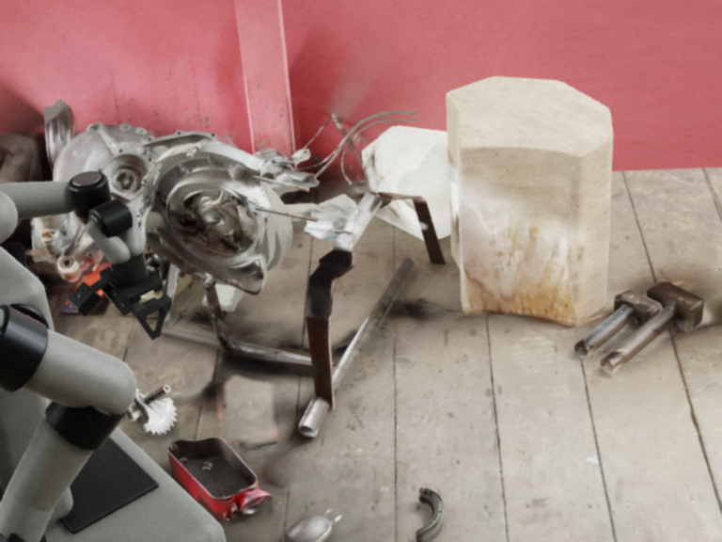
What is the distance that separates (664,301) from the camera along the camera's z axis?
2581 mm

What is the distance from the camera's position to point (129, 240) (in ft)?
7.058

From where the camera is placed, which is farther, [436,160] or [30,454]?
[436,160]

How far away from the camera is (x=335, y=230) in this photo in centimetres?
239.5

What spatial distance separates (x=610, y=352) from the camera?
2.491 m

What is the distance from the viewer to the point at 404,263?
2780 mm

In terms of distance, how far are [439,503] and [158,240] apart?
677 mm

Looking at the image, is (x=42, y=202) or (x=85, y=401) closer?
(x=85, y=401)

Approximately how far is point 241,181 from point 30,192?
34.5 centimetres

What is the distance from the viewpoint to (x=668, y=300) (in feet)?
8.439

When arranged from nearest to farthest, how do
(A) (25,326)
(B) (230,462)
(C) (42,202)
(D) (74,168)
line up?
(A) (25,326) → (C) (42,202) → (B) (230,462) → (D) (74,168)

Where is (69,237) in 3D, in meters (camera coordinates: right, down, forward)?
(-0.615, -0.070, 2.828)

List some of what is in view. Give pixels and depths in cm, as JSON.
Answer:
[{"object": "red open box", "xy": [227, 496], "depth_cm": 226.8}, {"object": "club hammer", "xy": [674, 301], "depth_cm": 256.6}, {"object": "curved metal shoe", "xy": [433, 531], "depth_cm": 215.6}, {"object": "small grey metal cover", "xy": [319, 524], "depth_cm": 216.8}, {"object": "engine", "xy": [225, 205], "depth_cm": 229.6}, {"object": "kickstart gear shaft", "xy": [161, 422], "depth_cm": 241.6}]

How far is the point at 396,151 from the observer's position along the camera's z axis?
9.573 ft

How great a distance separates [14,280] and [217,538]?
0.500 m

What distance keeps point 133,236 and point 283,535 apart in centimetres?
53.6

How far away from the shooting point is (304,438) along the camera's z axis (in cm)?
238.4

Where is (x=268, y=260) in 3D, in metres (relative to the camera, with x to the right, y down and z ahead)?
(-0.162, -0.019, 2.350)
